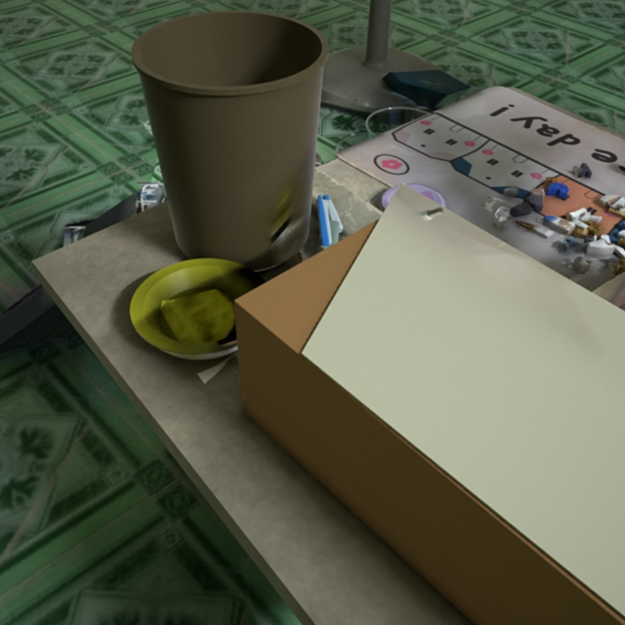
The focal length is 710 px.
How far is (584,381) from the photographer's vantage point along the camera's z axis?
0.390m

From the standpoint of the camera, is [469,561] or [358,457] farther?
[358,457]

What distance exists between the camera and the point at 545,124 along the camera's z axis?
881mm

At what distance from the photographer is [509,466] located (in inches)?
13.69

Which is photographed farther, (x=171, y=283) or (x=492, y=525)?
(x=171, y=283)

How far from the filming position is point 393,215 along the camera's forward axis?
49.5 cm

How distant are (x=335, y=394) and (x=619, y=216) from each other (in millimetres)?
486

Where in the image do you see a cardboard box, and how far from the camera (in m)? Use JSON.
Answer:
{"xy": [319, 429], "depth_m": 0.423}

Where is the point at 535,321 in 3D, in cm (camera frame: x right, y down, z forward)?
(13.3, 0.6, 42.2)

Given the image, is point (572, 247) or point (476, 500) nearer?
point (476, 500)

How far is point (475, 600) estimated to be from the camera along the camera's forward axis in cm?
37.8

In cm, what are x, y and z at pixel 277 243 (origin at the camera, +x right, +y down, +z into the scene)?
(-3.0, -5.8, 59.3)

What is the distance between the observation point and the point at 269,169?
1.760ft

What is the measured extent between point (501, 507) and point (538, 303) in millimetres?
150

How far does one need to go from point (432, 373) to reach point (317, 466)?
107 mm

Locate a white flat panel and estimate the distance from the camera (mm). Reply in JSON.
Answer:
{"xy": [460, 372], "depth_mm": 391}

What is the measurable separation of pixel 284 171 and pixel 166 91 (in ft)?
0.348

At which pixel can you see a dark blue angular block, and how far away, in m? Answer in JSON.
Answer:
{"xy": [417, 86], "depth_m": 1.298}

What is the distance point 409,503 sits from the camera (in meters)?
0.383

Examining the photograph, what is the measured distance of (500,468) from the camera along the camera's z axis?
1.137ft

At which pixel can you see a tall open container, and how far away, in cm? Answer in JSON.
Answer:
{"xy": [248, 79], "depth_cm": 61.8}
